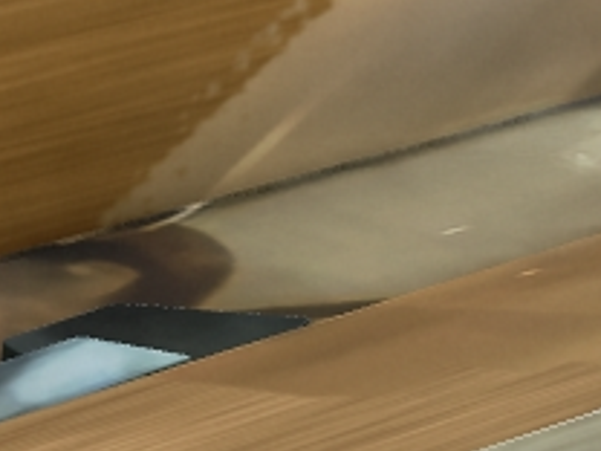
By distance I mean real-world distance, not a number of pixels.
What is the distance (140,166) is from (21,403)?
0.420 feet

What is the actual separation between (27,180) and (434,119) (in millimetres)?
147

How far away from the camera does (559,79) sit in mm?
1691

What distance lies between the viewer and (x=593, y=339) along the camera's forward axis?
59.78 inches

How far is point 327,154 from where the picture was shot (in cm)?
165.1

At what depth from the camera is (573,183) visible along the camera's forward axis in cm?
165.9

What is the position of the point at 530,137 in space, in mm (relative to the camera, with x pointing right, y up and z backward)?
(70, 27, -1680)

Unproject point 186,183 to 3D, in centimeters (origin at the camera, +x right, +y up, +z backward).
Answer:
(-3.4, 1.2, -162.4)

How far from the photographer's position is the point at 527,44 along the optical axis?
1675mm

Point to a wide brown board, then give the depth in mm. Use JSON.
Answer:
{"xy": [362, 437], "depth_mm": 1462}

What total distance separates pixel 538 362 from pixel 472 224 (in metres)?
0.136

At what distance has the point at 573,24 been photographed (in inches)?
66.20

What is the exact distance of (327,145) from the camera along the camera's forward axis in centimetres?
164.9

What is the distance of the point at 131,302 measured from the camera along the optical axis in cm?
158.3
